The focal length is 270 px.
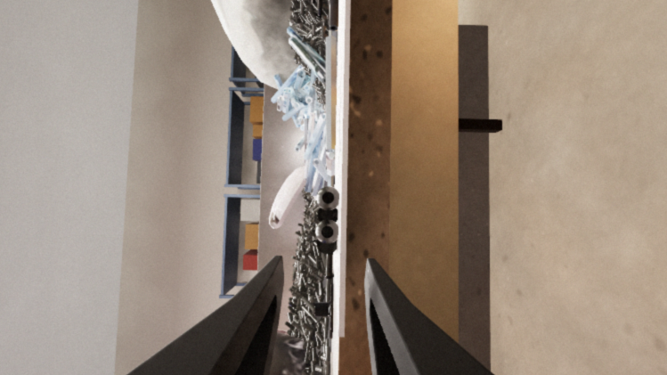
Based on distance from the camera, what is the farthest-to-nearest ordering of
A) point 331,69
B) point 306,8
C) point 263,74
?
point 263,74 → point 306,8 → point 331,69

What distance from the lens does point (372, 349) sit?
0.092 meters

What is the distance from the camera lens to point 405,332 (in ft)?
0.203

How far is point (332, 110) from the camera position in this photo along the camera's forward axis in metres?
0.400

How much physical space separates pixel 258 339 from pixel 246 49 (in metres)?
0.790

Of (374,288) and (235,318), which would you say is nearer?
(235,318)

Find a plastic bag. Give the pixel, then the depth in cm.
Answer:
(288, 191), 90.5 cm

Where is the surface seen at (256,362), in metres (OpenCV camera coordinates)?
(-0.024, 0.056, 0.086)

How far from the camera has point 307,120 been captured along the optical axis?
81.4 centimetres

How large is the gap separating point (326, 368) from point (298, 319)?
20.8 cm

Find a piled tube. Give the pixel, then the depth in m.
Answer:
(305,57), 0.576 m

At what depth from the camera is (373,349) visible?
9.1 centimetres

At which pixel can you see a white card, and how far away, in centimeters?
(341,308), 11.7 centimeters

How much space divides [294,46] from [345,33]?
545mm

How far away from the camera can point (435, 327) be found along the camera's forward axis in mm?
64

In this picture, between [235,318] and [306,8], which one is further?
[306,8]

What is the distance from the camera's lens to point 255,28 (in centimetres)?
66.6

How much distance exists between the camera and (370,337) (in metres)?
0.097

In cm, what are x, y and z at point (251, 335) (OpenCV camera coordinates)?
(-2.1, 3.9, 7.1)

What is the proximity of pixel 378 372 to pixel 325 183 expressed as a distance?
65.0 cm
